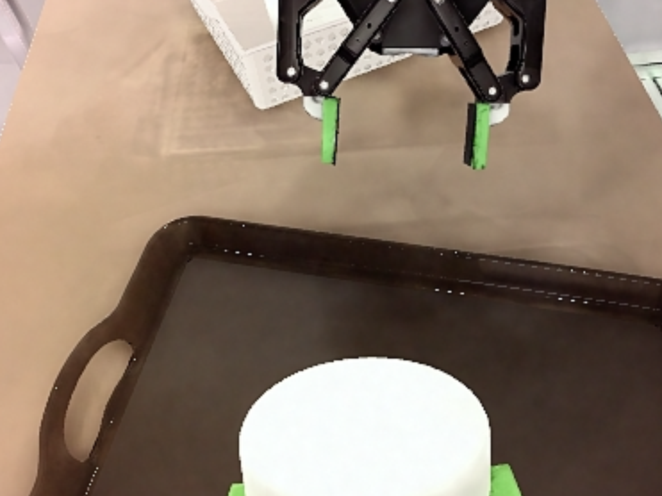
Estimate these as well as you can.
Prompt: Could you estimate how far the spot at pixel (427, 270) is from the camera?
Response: 44.4 cm

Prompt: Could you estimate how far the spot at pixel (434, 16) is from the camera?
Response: 32.1 cm

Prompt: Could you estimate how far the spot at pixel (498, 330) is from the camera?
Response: 42.2 cm

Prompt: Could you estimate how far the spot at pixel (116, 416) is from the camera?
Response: 40.6 cm

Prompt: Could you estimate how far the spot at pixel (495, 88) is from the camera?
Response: 33.3 cm

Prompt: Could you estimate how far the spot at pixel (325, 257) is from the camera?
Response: 45.8 cm

